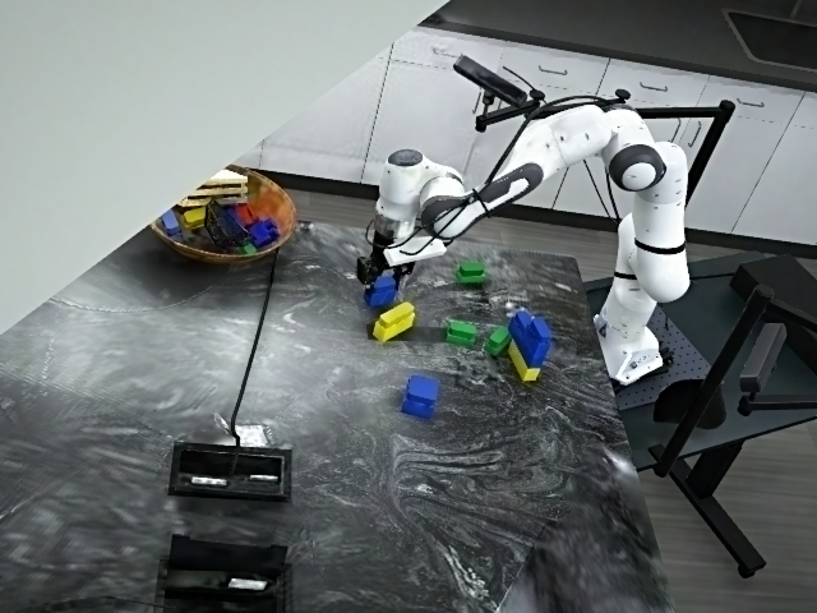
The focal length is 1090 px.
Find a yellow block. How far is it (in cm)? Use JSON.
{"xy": [396, 321], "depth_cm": 236.5}
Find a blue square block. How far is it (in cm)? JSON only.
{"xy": [419, 402], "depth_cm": 221.0}
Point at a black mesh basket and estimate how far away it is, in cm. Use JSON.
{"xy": [245, 233], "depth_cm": 242.0}
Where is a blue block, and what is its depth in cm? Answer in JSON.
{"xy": [383, 294], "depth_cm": 243.0}
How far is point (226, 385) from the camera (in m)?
2.18
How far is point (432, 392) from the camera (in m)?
2.21
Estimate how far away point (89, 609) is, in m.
1.76
